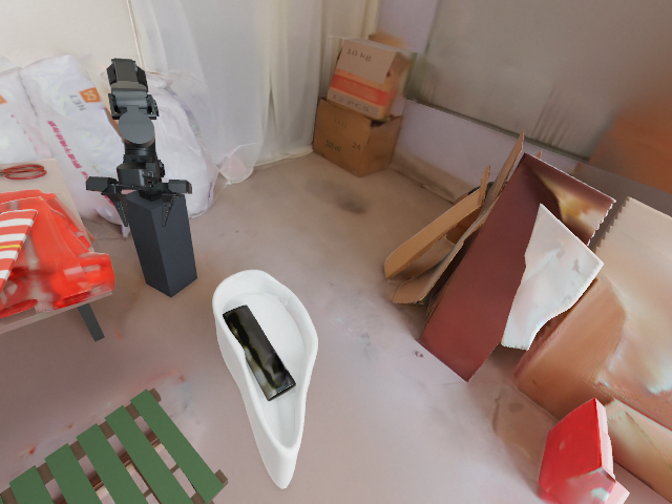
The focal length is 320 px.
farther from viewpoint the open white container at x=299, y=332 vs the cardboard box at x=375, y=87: cardboard box
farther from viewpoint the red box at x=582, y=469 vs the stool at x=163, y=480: red box
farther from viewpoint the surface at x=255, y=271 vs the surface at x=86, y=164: surface at x=86, y=164
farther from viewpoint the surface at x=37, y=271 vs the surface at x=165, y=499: surface at x=37, y=271
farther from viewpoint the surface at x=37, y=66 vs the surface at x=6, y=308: surface at x=37, y=66
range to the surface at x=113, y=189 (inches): 25.6
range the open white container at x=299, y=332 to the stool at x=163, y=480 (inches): 20.6
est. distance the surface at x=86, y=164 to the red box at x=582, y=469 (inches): 79.3
